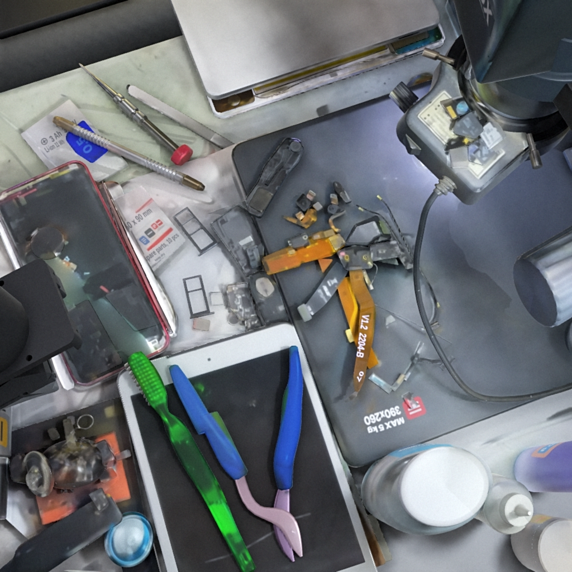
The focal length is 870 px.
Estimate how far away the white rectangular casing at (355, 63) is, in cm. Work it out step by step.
True size ≈ 20.9 cm
Edges: (210, 107), (445, 36)
Size in the image = √((445 − 210)² + (107 − 36)²) = 245 px
Depth = focal length × true size / size in the image = 870 × 20.9 / 245 = 74.2 cm
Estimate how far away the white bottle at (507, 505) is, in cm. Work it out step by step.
True size ≈ 3.5 cm
Edges: (497, 531), (517, 481)
Size in the image = √((517 − 497)² + (531 − 481)²) = 54 px
Depth = focal length × true size / size in the image = 870 × 3.5 / 54 = 56.4 cm
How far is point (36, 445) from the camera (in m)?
0.630
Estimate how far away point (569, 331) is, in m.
0.646
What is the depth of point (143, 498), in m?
0.634
